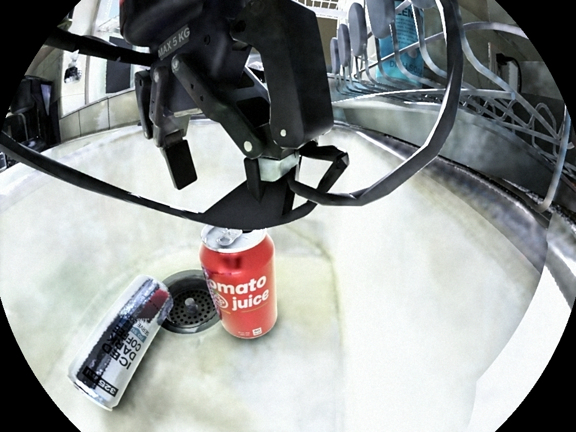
> How far away from the viewer does the gray dish rack at (480, 142) sit? Tell me briefly.
Approximately 0.062m.
> Depth-wise, the spot at (424, 241) or the coffee can at (135, 324): which comes first? Tell me briefly.
The spot at (424, 241) is in front.
> Tell me how far into the scene the spot at (293, 406) sits, measured from the camera. Tell me briefly.
Estimated at 0.128m.
> Tell me if the spot at (344, 179) is farther away than the spot at (295, 347).
Yep.
> How far are the gray dish rack at (480, 142) and the coffee can at (135, 324) from each other? Tell me briefly.
It comes to 0.281m.
> Under 0.3m from the camera, the spot at (82, 170)?
Yep.
> What's the depth of the spot at (383, 234) in this frame? Tell me briefly.
I'd estimate 0.131m.
